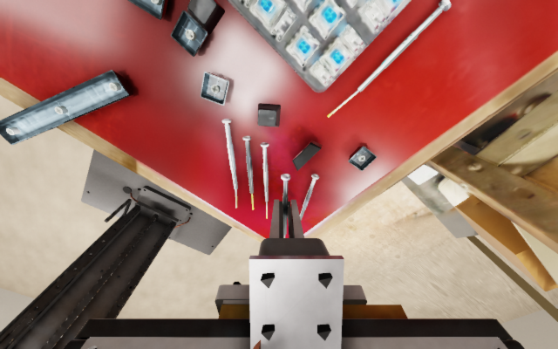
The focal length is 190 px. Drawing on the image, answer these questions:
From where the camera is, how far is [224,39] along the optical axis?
0.13 m

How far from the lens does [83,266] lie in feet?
1.47

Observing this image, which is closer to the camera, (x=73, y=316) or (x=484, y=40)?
(x=484, y=40)

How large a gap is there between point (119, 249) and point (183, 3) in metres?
0.65

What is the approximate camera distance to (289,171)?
0.603 ft

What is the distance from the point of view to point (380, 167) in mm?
181

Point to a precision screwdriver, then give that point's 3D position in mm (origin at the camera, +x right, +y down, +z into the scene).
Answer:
(248, 166), at (-27, -7, 175)

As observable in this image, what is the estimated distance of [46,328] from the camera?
376 mm

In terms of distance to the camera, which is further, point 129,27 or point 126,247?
point 126,247

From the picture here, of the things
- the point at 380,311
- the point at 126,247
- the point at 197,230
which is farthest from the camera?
the point at 197,230

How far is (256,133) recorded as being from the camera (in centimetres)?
16.5

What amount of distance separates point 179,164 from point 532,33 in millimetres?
282

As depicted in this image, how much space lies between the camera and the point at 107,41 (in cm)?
13.3

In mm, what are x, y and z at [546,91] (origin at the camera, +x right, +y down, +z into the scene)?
(532, -166, 386)

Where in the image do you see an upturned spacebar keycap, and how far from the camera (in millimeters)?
(112,90), 144 millimeters

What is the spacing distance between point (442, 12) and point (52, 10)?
0.25 metres

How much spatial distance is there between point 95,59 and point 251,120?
0.12m

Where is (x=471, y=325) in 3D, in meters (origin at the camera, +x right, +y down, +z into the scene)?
(0.069, 0.054, 0.069)

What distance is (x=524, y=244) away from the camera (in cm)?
58.4
